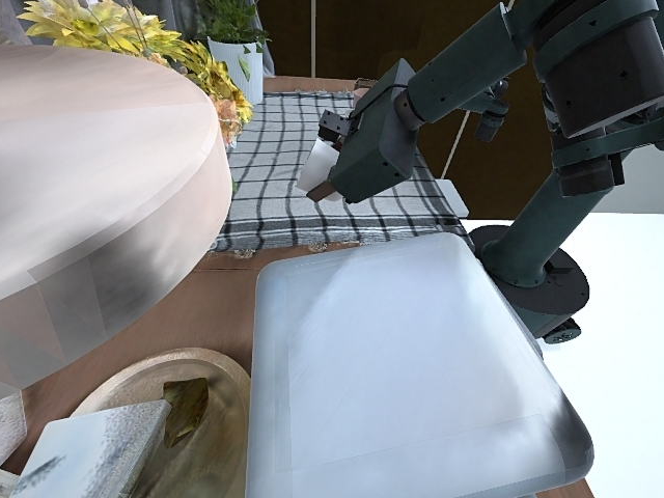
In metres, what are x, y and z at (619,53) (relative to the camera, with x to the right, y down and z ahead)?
(0.166, -0.112, 0.151)

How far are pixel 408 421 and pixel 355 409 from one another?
0.027 meters

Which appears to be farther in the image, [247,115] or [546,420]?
[247,115]

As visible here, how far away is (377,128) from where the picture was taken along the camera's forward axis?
0.259m

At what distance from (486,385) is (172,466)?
27.0cm

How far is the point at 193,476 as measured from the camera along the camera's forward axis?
24.2cm

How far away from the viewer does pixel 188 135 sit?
0.327 feet

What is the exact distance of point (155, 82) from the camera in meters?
0.128

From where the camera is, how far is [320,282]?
7.96 inches

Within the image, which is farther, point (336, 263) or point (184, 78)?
point (336, 263)

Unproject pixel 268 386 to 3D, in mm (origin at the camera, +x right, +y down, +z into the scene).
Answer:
(-36, 79, 159)

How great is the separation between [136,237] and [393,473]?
0.469 ft

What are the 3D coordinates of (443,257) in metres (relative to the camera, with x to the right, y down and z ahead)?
(0.086, 0.007, 0.206)

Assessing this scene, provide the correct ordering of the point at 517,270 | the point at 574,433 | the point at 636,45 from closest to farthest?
1. the point at 574,433
2. the point at 636,45
3. the point at 517,270

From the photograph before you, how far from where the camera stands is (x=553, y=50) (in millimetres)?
170

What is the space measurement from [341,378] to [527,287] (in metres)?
1.121

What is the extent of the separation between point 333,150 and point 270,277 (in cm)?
22.2

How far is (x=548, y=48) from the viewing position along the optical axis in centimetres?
17.2

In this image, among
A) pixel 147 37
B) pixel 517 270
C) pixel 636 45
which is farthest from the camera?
pixel 517 270

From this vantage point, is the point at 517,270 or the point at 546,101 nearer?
the point at 546,101

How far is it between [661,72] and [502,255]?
99.9 centimetres

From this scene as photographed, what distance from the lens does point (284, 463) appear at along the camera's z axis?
13.4 cm

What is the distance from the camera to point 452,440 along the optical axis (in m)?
0.130
